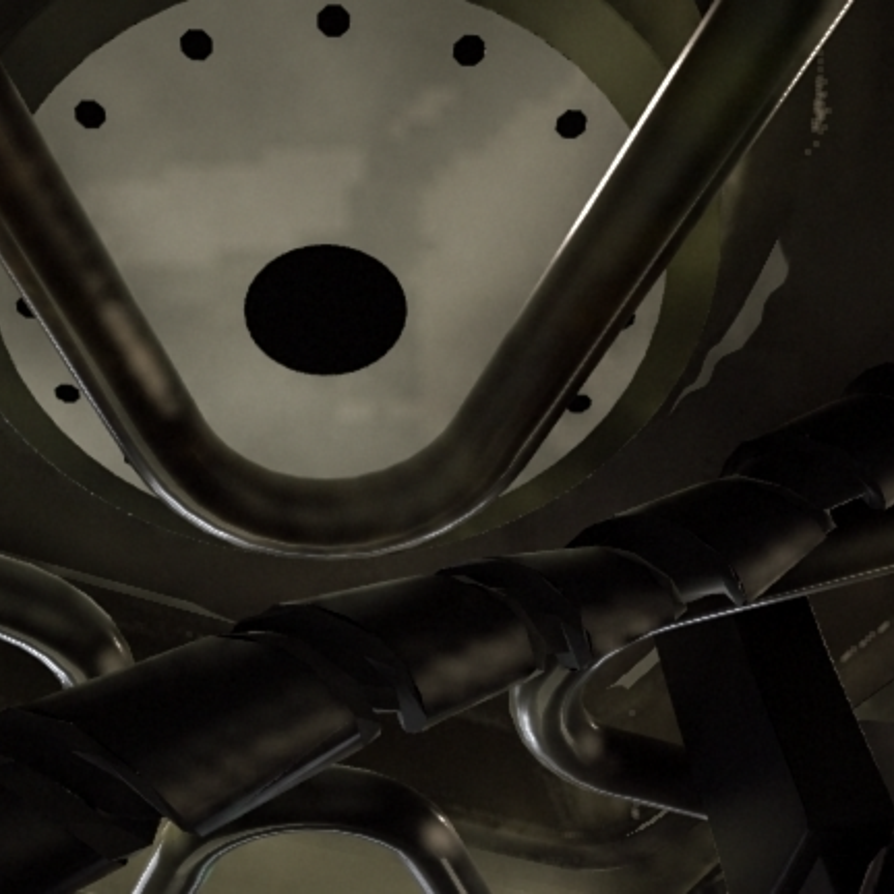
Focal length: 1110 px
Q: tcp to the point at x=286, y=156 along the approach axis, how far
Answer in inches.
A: About 0.4 inches
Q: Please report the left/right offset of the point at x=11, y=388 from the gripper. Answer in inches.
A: Left: 1.4 inches
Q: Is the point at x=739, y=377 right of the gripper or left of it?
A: Right
